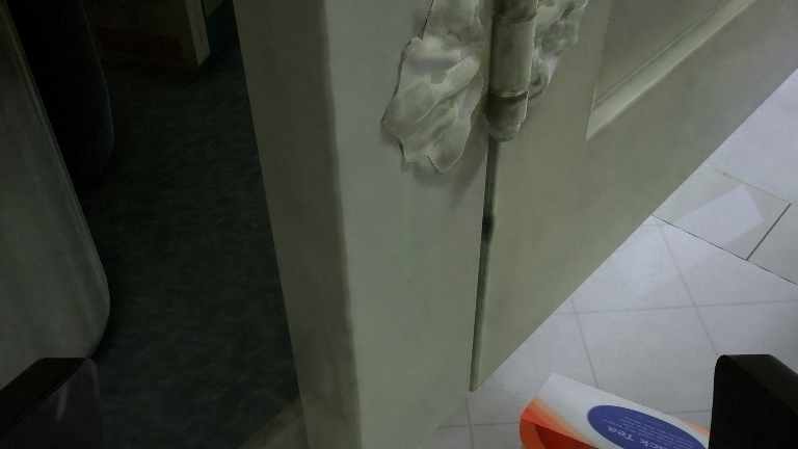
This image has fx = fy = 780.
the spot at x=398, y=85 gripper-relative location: Left: 0 cm, up: 4 cm and forward: 3 cm.
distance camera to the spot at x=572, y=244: 24 cm.
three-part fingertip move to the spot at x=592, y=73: Right: 5 cm, up: 5 cm and forward: 9 cm.
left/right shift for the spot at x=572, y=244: Right: 5 cm.
